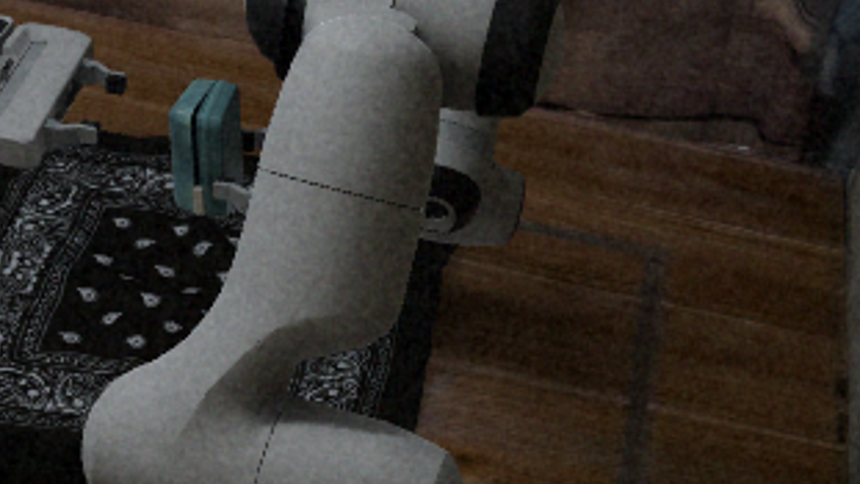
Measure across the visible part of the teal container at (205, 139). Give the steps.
Physical size ≈ 13.1 cm
Edge pixels: (203, 80), (209, 215)
Apparent size = √((209 - 203)² + (215 - 80)²) = 135 px
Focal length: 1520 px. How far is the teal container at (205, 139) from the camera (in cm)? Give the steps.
Depth = focal length · physical size / apparent size = 1520 · 13.1 / 135 = 147.5 cm
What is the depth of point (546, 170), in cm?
188.3
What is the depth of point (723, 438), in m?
1.592
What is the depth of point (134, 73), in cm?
190.1
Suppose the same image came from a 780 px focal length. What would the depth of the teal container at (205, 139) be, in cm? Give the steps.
Depth = focal length · physical size / apparent size = 780 · 13.1 / 135 = 75.7 cm
